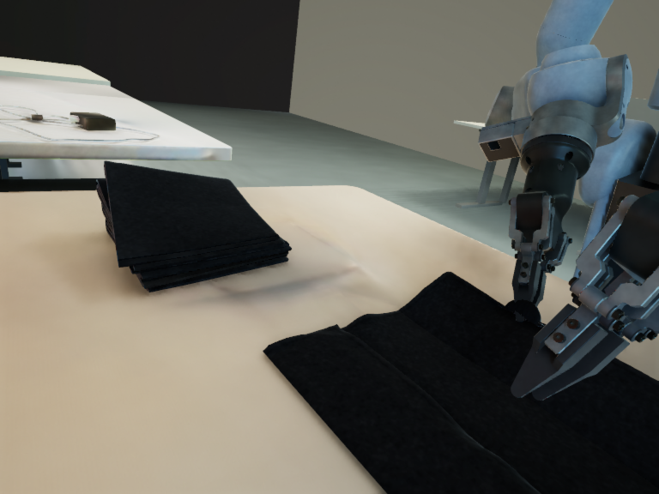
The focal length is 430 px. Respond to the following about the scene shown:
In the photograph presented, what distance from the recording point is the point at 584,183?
65.9 cm

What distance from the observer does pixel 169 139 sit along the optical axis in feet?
3.609

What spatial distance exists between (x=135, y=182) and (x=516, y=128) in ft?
1.469

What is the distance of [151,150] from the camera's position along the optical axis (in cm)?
100.4

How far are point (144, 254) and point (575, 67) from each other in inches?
19.58

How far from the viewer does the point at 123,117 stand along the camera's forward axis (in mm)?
1322

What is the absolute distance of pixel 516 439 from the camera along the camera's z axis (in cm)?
29.4

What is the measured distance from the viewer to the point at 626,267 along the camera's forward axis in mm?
213

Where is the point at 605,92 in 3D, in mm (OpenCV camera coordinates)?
(304, -170, 471)

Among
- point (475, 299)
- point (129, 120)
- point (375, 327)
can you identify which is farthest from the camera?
point (129, 120)

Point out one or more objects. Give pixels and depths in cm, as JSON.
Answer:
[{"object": "black power adapter", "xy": [92, 121], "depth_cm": 105.4}, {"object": "folded black towel", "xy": [204, 209], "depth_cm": 50.6}]

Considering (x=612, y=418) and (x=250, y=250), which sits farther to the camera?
(x=250, y=250)

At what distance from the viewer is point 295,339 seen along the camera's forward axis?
14.19 inches

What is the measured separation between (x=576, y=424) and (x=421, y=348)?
0.414 feet

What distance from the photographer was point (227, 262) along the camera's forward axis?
1.501 ft

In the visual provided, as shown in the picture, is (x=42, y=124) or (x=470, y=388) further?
(x=42, y=124)

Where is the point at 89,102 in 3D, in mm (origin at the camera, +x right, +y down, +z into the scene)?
(-866, -522, 1546)

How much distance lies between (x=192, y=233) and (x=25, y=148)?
652 mm
